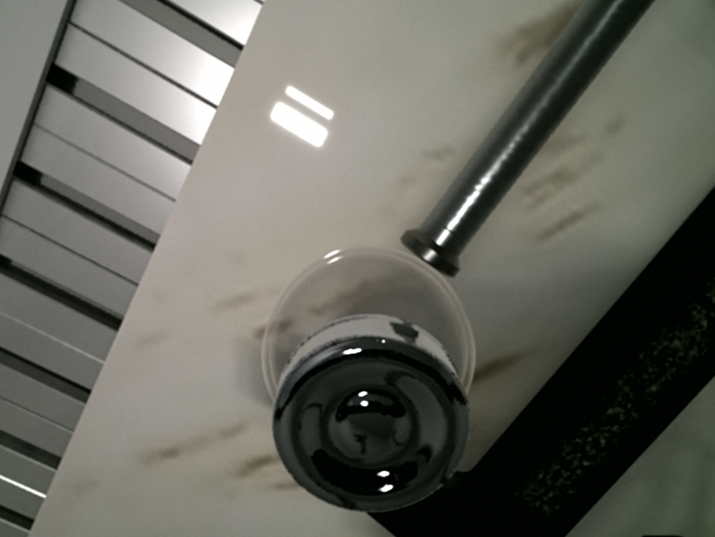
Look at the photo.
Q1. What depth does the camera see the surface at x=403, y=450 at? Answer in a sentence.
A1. The distance from the camera to the surface at x=403, y=450 is 10.3 centimetres.

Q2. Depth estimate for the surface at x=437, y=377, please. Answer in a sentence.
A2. From where the picture was taken, the surface at x=437, y=377 is about 9.6 centimetres away.

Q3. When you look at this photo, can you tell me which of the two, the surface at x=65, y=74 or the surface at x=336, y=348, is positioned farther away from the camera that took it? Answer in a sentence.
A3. For the surface at x=65, y=74 versus the surface at x=336, y=348, the deeper object is the surface at x=65, y=74.

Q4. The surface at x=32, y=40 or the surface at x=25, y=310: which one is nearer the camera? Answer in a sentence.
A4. Of the two, the surface at x=32, y=40 and the surface at x=25, y=310, the one nearest the camera is the surface at x=32, y=40.

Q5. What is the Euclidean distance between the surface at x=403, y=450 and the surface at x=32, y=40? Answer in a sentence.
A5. As the crow flies, the surface at x=403, y=450 to the surface at x=32, y=40 is 20.7 centimetres.

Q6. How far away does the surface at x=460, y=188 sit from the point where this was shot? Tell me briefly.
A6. The surface at x=460, y=188 sits 14.3 centimetres from the camera.

